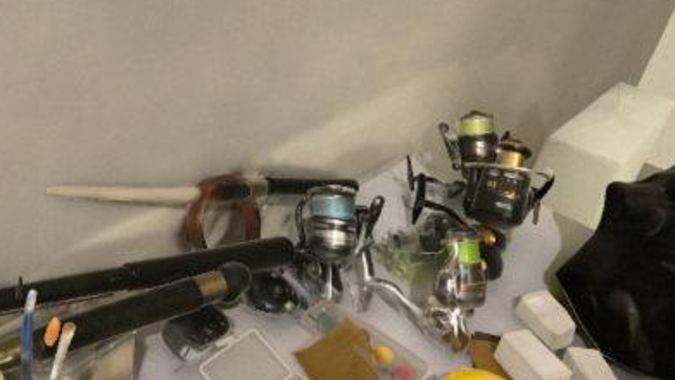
Let me check the distance from the silver reel at (461, 292) to the fishing reel at (335, 239). Tell me briefly.
Answer: Close to 12.7 centimeters.
How far away from the viewer does the fishing reel at (335, 239) sit? Tell me briefly.
Answer: Roughly 63.1 centimeters from the viewpoint.
the silver reel at (461, 292) further than 97 centimeters from cam
Answer: Nope
how far away is point (434, 190) from point (142, 263)
Tell me briefly.
Answer: About 49.4 centimeters, straight-line.
